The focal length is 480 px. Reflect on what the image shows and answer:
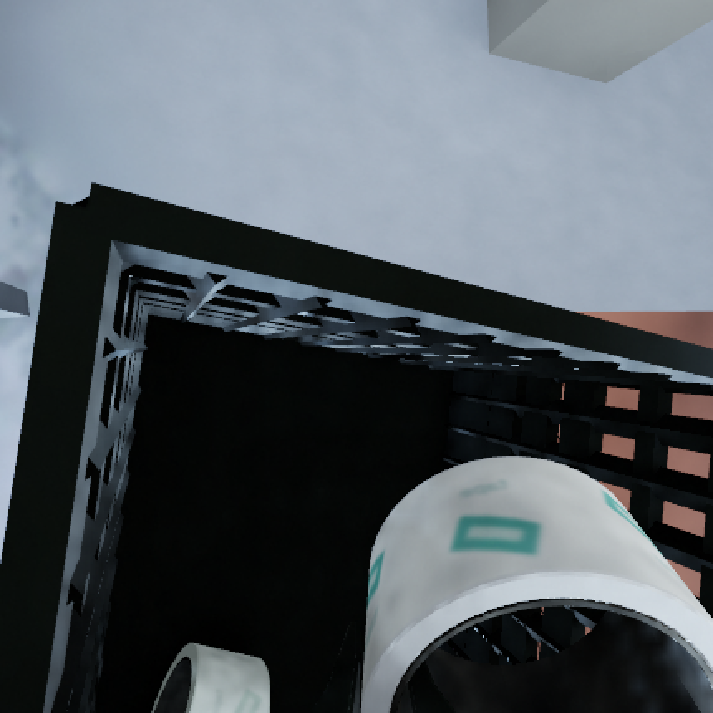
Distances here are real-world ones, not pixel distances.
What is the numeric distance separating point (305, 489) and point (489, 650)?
0.188 meters

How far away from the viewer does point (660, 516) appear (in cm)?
26.9

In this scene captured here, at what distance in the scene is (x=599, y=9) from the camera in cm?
124.9

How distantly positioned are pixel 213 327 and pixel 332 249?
0.884ft

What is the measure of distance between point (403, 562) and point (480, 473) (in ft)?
0.115

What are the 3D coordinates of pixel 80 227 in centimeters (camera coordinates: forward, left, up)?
(10.9, 6.3, 2.9)

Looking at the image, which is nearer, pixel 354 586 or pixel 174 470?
pixel 174 470

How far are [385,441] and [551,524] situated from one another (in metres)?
0.320

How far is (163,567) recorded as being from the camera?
370mm

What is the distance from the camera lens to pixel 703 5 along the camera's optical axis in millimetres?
1241

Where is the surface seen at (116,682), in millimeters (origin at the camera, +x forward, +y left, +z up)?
(360, 174, -237)

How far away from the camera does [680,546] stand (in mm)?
247

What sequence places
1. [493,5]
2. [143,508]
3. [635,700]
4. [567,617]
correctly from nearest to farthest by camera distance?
[635,700]
[567,617]
[143,508]
[493,5]

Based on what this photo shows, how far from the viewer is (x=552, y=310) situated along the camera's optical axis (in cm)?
16.1

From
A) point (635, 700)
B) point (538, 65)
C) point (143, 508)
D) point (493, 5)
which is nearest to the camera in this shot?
point (635, 700)

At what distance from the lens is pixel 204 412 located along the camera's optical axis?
0.378 m

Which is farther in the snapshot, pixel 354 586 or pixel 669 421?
pixel 354 586

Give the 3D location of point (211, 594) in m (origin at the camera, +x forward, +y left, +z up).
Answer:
(0.383, 0.113, -0.186)

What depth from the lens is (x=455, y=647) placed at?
40.8 cm

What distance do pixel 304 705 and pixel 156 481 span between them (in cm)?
23.1

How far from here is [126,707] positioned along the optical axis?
36.3cm

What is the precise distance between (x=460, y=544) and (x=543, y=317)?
0.264 ft

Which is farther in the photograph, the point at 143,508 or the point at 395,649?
the point at 143,508
